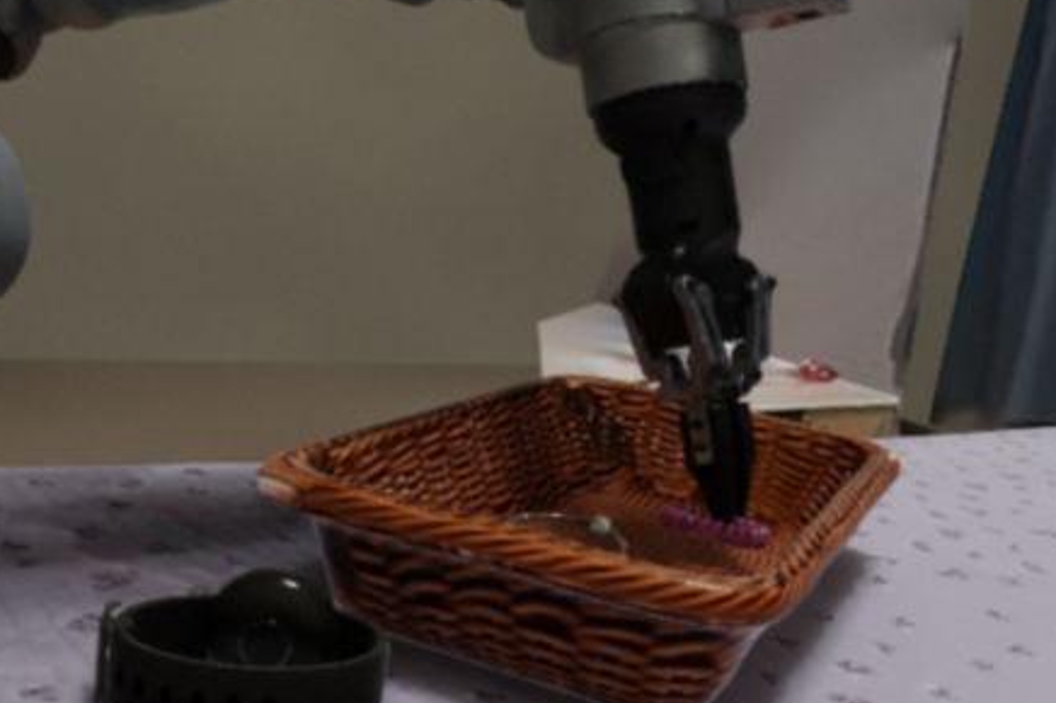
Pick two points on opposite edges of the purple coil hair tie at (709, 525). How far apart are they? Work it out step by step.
Actual size ≈ 5.1 cm
Edges: (659, 515), (770, 539)
Size in pixels = sqrt((770 - 659)^2 + (539 - 515)^2) = 114 px
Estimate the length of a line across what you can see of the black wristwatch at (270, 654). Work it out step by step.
Actual size ≈ 8.5 cm
Edges: (96, 654), (389, 654)
Size in pixels = 389 - 96 = 293 px
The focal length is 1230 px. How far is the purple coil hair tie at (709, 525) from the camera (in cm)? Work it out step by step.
Distance from the camera = focal length * actual size / size in pixels = 1230 * 5.1 / 114 = 55.0 cm
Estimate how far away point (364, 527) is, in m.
0.415
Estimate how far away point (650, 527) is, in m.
0.617
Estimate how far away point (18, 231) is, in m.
0.786
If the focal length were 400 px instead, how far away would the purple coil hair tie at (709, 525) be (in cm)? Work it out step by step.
Distance from the camera = focal length * actual size / size in pixels = 400 * 5.1 / 114 = 17.9 cm
